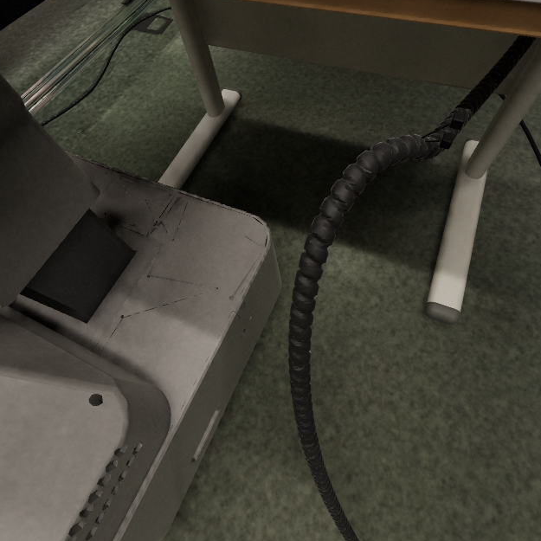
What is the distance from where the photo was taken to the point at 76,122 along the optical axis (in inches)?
40.72

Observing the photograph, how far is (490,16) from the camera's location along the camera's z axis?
0.17 meters

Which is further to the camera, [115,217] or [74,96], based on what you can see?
[74,96]

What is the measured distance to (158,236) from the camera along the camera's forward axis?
513mm

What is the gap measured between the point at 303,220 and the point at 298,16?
416mm

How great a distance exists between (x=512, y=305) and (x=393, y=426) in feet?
1.12

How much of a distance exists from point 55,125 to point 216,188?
2.041 ft

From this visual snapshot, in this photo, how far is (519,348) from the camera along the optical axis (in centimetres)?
62.1

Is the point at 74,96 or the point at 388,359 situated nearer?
the point at 388,359

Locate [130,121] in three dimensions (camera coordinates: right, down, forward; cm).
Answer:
(-43.7, -46.6, 100.8)

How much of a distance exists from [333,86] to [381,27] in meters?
0.41

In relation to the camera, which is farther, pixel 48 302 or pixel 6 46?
pixel 6 46

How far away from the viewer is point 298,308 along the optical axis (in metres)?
0.19

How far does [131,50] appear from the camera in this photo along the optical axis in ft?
3.83

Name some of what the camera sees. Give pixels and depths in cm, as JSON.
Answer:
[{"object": "wrapped cable", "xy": [418, 149], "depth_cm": 18.3}]

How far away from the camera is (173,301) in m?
0.46

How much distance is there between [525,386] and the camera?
1.952 feet

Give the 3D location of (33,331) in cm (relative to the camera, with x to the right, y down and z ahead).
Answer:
(-25.4, 6.5, 36.2)
